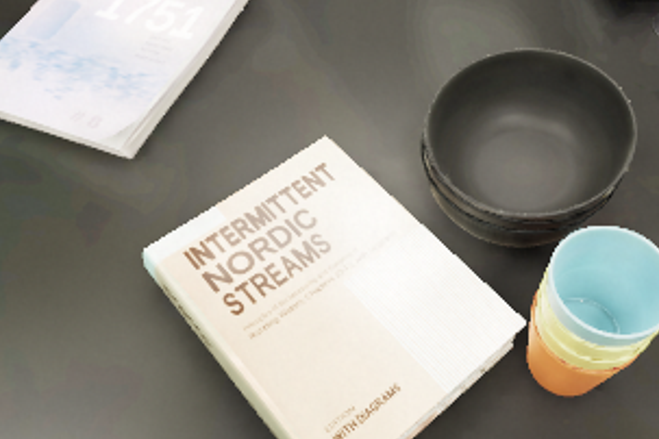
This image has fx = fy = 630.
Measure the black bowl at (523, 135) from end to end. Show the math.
True span ≈ 17.3 cm
Opposite edges: (424, 134), (637, 134)
Apparent span = 637 − 424 = 213 px
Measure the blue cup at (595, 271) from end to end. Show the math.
True span ≈ 7.8 cm
Opposite edges: (563, 239), (654, 330)
Apparent span = √((654 − 563)² + (330 − 239)²) = 129 px
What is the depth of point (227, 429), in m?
0.478
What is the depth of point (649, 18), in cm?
72.4
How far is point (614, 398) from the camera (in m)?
0.491
